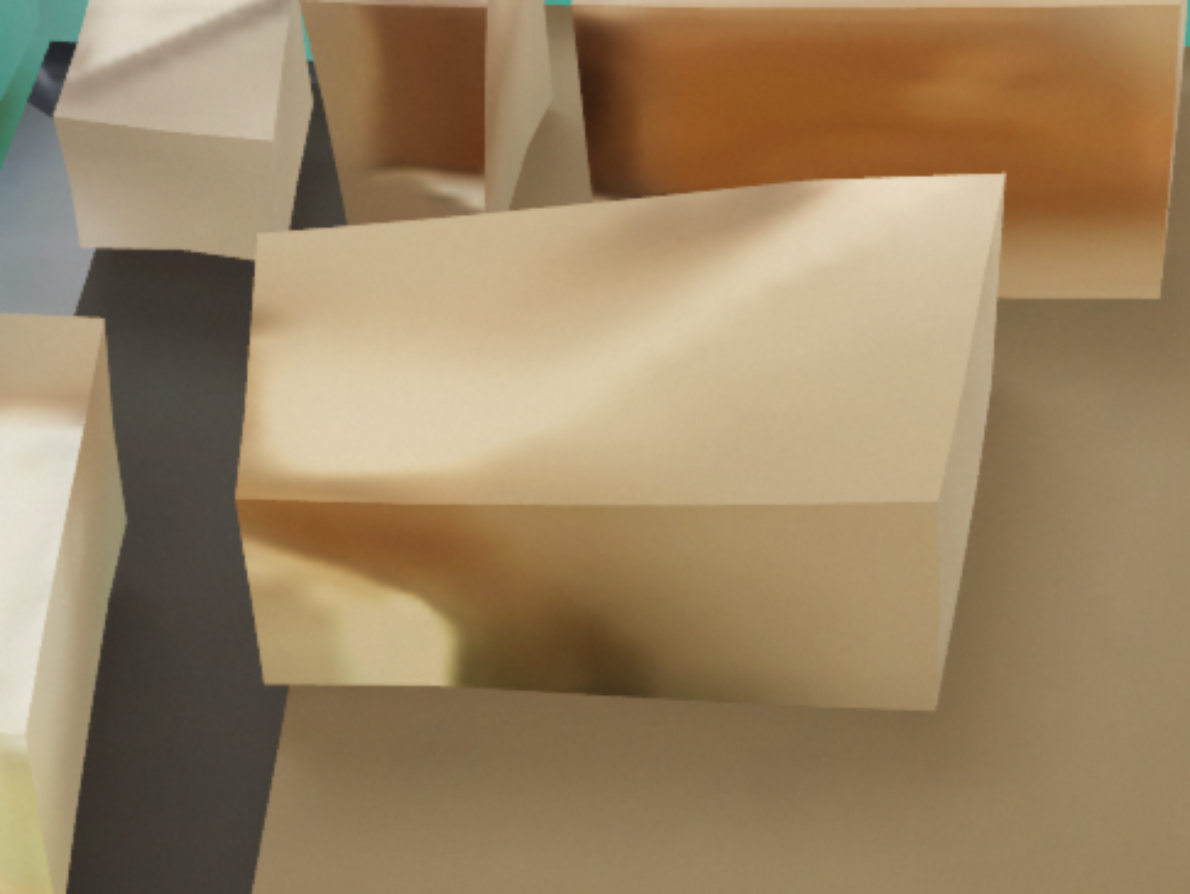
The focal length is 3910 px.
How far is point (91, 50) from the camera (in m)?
0.680
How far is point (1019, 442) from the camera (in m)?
0.605
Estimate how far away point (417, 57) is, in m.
0.612
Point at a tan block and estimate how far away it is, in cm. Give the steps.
Position in the image: (613, 373)
Endpoints: (245, 411), (981, 444)
Size in pixels = √((981 − 245)² + (444 − 411)²) = 737 px
Actual size ≈ 10.4 cm
Distance = focal length × actual size / size in pixels = 3910 × 10.4 / 737 = 55.2 cm
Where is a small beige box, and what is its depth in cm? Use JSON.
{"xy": [206, 138], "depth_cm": 65.9}
